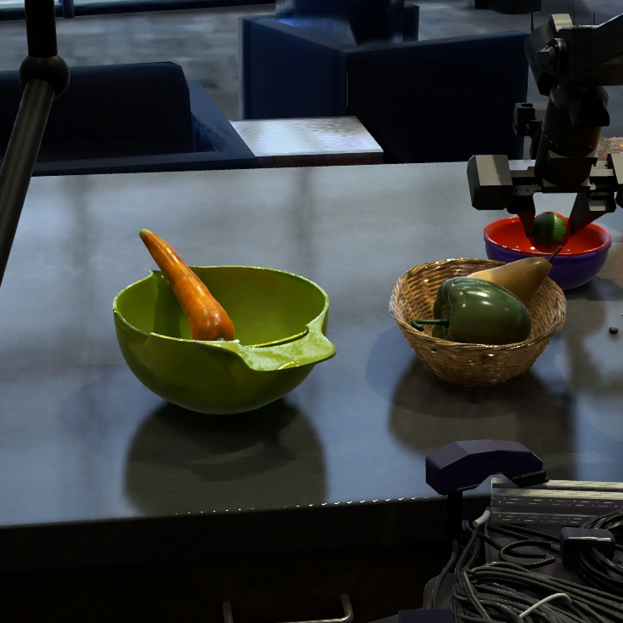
(1) I'm trying to figure out if the spot at (94,492) or the orange carrot located at (191,300) is closer to the camera. Which?
Solution: the spot at (94,492)
(2) What's the camera depth reading for the spot at (561,226)?
Solution: 153 centimetres
(3) What's the straight distance from the orange carrot located at (191,300) over to the spot at (301,351)?
Solution: 17 centimetres
(4) If you stretched a string from the spot at (94,492) straight to the spot at (589,472), how long would it be?
Solution: 39 centimetres
(5) I'm trying to tell which is farther from the camera, the spot at (589,472) or the spot at (621,78).
Solution: the spot at (621,78)
(6) Give the depth of the spot at (76,407) relative to the camera.
Solution: 125 centimetres
(7) What's the range from the camera to the spot at (273,551)?
Solution: 110 centimetres
(8) Need depth of the spot at (301,351) from the camera.
Solution: 115 centimetres
